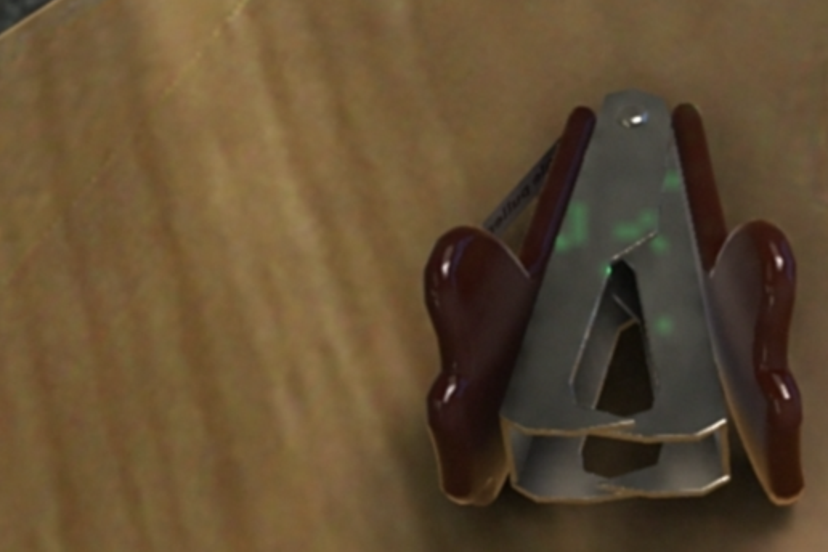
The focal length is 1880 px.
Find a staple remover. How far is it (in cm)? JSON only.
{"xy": [653, 211], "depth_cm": 20.5}
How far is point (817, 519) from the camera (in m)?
0.20
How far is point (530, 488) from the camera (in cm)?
18.9
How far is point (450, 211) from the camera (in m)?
0.23
